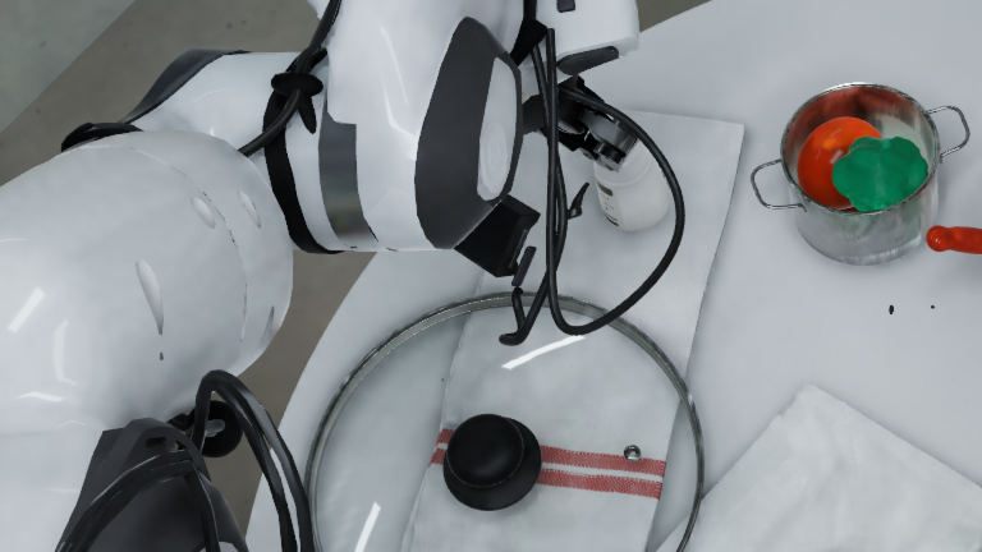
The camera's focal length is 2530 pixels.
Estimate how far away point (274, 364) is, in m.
2.41
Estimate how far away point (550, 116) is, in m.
1.26
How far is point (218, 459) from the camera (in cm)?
237.3
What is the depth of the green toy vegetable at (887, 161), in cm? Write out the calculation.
Actual size ≈ 5.1 cm
Edges: (850, 199), (909, 140)
Size in pixels = √((909 - 850)² + (199 - 140)²) = 83 px
Distance from the camera = focal length · actual size / size in pixels = 2530 · 5.1 / 83 = 155.5 cm
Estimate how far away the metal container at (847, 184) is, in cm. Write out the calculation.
Actual size ≈ 10.9 cm
Edges: (819, 252), (889, 86)
Size in pixels = √((889 - 819)² + (252 - 86)²) = 180 px
Distance from the camera = focal length · actual size / size in pixels = 2530 · 10.9 / 180 = 153.2 cm
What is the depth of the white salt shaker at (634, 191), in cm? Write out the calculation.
Actual size ≈ 4.3 cm
Edges: (599, 199), (667, 185)
Size in pixels = √((667 - 599)² + (199 - 185)²) = 69 px
Distance from the camera = focal length · actual size / size in pixels = 2530 · 4.3 / 69 = 157.7 cm
